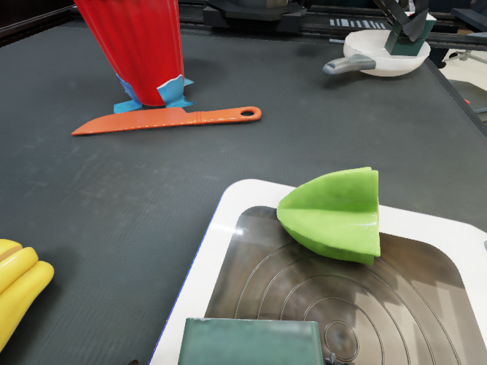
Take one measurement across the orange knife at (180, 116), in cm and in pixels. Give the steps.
True size ~ 19.3 cm
Endpoints: (83, 124), (260, 110)
Apparent size = sqrt((260 - 83)**2 + (124 - 110)**2) = 178 px
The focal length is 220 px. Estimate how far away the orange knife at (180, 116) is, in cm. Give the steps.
Depth = focal length * true size / apparent size = 220 * 19.3 / 178 = 23.9 cm
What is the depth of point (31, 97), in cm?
27.3
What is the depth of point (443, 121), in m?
0.253
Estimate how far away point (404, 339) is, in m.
0.089
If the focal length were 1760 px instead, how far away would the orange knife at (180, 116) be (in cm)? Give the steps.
Depth = focal length * true size / apparent size = 1760 * 19.3 / 178 = 190.8 cm
